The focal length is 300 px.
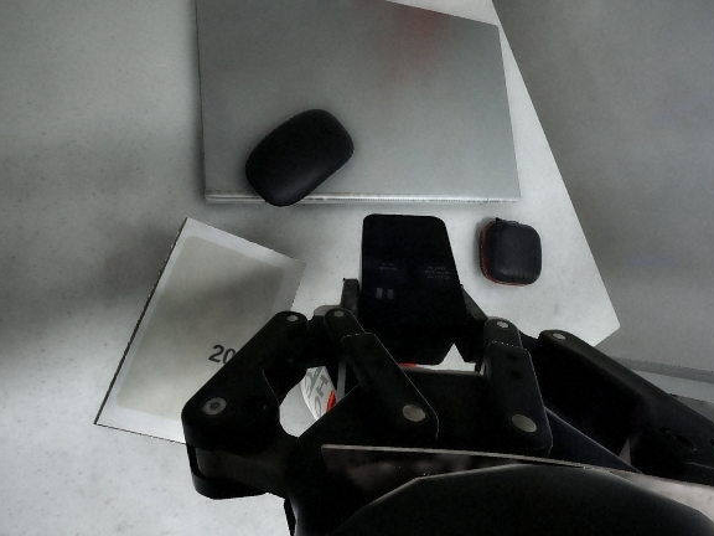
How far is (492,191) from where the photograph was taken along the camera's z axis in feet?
1.22

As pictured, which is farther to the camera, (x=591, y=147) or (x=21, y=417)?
(x=591, y=147)

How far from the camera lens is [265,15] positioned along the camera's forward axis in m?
0.29

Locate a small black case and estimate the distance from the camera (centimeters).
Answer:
(521,245), 36.2 centimeters

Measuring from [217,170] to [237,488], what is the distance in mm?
252

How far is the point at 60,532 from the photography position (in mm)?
213

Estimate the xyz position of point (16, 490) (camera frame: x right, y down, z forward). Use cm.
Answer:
(-25.6, 16.6, 20.6)

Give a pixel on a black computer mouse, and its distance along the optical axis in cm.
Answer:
(300, 156), 25.7 cm

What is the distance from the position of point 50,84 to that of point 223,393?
0.33 m

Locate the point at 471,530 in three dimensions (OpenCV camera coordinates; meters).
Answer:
(0.013, 0.030, 0.035)

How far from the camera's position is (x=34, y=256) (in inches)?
8.73

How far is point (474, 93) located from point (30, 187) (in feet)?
1.49

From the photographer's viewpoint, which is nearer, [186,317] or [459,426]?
[459,426]

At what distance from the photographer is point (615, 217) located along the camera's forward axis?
18.73 inches

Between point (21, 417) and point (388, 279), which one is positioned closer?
point (388, 279)

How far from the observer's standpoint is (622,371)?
103 mm

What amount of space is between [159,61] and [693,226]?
2.070ft

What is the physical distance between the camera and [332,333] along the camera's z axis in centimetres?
11.1

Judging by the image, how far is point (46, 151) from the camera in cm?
23.1
